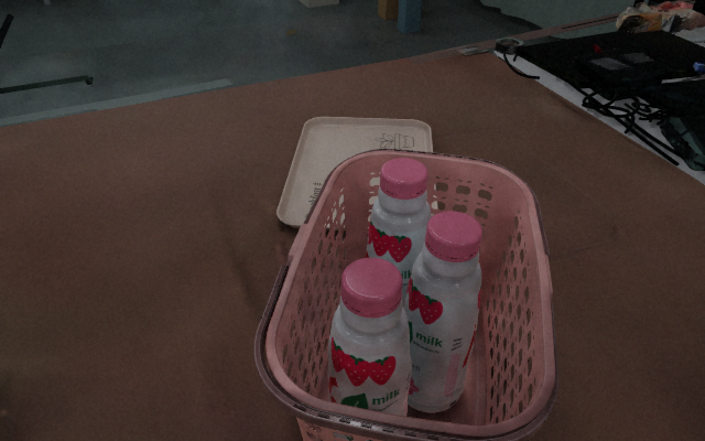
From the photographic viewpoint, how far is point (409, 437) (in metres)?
0.28

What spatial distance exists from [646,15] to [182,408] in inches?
52.42

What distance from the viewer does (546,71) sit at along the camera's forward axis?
3.555 ft

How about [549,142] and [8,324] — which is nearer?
[8,324]

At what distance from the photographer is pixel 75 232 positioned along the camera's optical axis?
67.7 centimetres

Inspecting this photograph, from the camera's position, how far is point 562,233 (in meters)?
0.67

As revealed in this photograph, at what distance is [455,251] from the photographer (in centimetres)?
35.0

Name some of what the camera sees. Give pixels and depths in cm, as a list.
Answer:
- pink basket [445, 427]: 28.4 cm

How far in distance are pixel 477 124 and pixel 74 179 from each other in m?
0.67

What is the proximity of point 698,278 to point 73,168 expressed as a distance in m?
0.89

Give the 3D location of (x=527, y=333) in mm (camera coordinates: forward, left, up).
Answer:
(375, -130, -84)

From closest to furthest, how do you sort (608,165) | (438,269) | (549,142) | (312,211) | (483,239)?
(438,269) < (312,211) < (483,239) < (608,165) < (549,142)

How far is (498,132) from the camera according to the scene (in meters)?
0.88

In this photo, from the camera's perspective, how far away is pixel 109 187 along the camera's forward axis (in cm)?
75.6

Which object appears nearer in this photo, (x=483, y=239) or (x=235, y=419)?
(x=235, y=419)

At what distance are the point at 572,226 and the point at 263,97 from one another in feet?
2.02

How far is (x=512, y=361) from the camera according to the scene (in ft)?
1.31

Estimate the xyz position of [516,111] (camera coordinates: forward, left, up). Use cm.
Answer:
(93.8, -30.5, 20.2)
